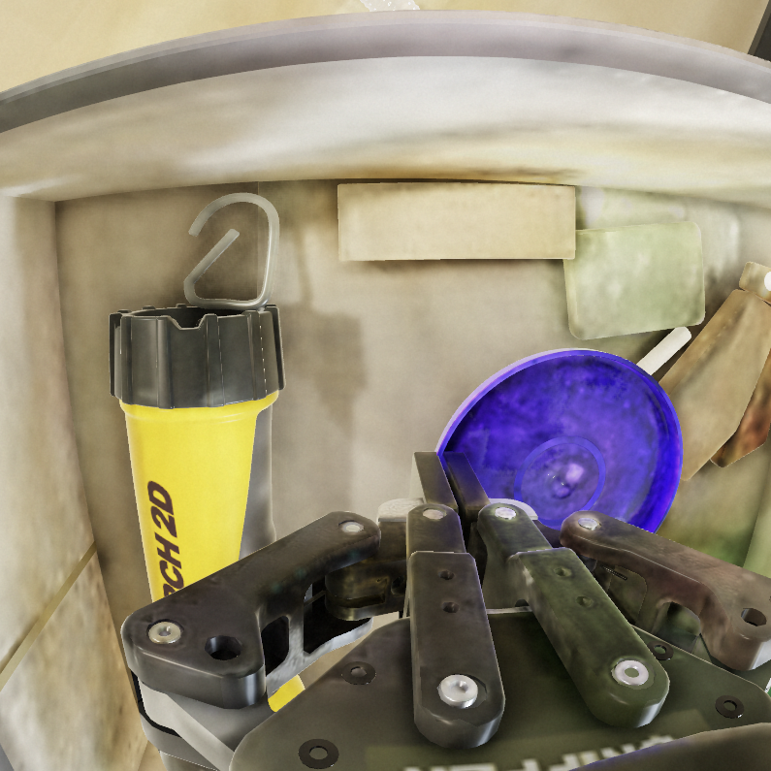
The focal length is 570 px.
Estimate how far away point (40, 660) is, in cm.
15.7
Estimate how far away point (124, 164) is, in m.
0.141
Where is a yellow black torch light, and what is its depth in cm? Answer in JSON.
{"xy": [209, 353], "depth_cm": 14.5}
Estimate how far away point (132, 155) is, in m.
0.133
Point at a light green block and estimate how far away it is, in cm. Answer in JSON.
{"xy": [601, 288], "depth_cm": 18.1}
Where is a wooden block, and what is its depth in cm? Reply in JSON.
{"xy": [466, 229], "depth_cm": 17.2}
